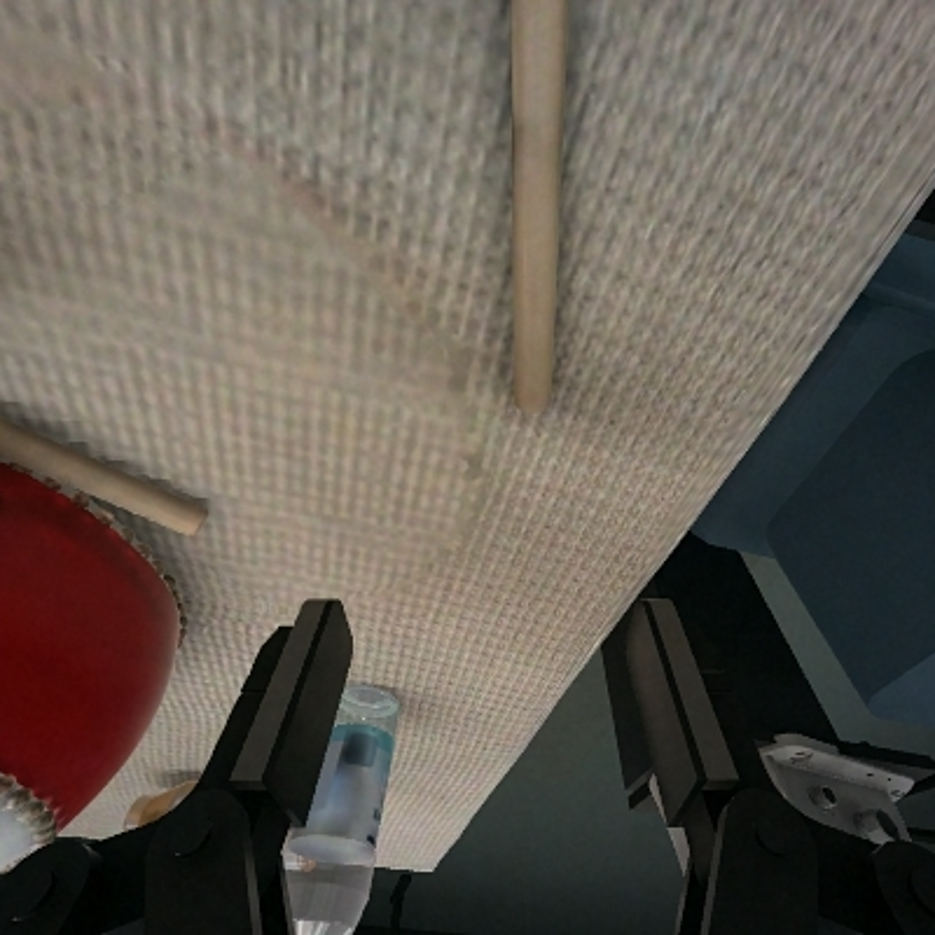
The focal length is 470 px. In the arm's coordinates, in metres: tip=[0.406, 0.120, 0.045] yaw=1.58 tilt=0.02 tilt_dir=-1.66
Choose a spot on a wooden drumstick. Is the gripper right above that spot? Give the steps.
Wooden drumstick: pixel (536, 157)
Spot straight below the gripper: (498, 393)
Error right in the picture: about 0.012 m
Error up in the picture: about 0.086 m
Picture right, in the arm's axes = (cos(yaw), sin(yaw)) = (cos(1.58), sin(1.58)) = (-0.009, 1.000)
Picture up, in the arm's axes = (-sin(yaw), cos(yaw)) = (-1.000, -0.009)
Move = error right * picture right + error up * picture up = 0.012 * (-0.009, 1.000) + 0.086 * (-1.000, -0.009) = (-0.086, 0.011) m
Goal = tip + move = (0.406, 0.120) + (-0.086, 0.011) = (0.320, 0.131) m
Length of the move = sqrt((-0.086)^2 + 0.011^2) = 0.087 m
Lined up (within 0.02 m)? 0.087 >= 0.02, so no
